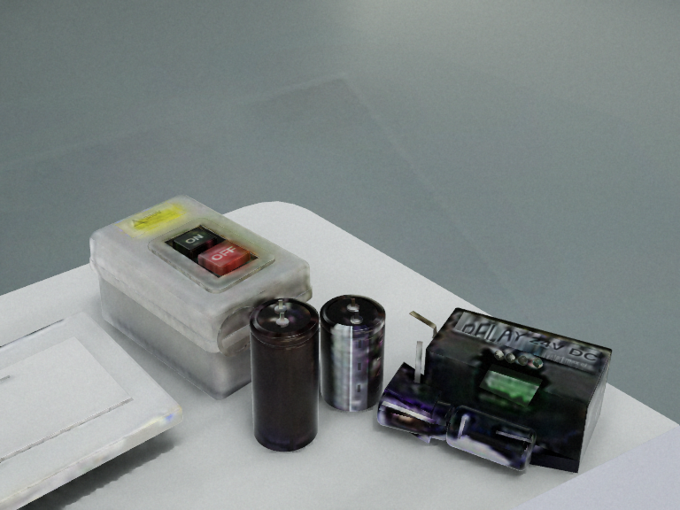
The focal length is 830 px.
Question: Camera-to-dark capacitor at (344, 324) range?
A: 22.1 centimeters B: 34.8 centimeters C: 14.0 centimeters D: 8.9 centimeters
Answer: B

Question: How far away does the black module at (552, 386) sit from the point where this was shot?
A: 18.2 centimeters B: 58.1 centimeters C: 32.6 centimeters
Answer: C

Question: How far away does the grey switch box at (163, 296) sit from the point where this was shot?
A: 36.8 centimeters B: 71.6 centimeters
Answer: A

